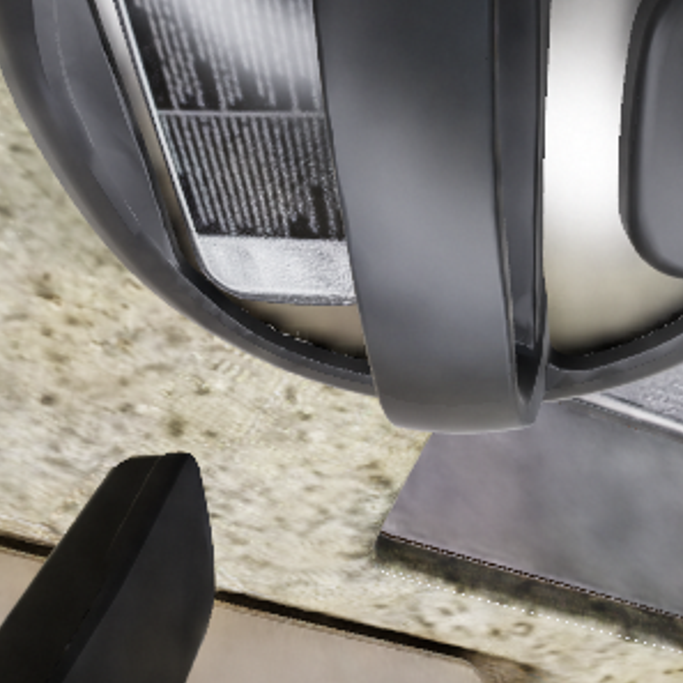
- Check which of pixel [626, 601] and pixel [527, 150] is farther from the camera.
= pixel [626, 601]
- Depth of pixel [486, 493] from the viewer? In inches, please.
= 17.1
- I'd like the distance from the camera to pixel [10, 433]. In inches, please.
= 13.9
